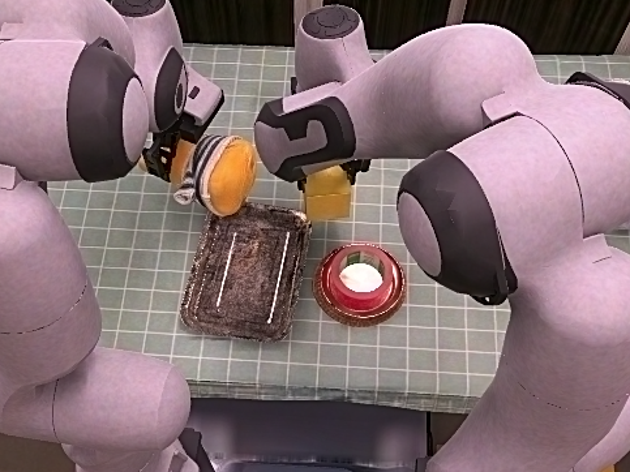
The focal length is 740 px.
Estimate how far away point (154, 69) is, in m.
0.938
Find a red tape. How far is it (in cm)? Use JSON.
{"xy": [377, 257], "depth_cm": 121.9}
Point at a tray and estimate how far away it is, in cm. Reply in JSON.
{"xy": [225, 303], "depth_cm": 124.3}
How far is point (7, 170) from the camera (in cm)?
57.9
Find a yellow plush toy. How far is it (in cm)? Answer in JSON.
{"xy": [211, 171], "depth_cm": 117.1}
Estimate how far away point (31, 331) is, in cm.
63.0
